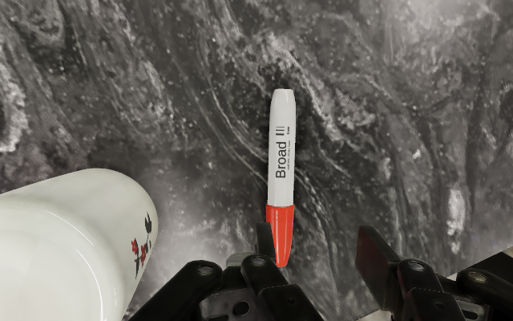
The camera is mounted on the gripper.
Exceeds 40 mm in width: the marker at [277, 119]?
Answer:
no
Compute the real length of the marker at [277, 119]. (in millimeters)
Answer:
88 mm
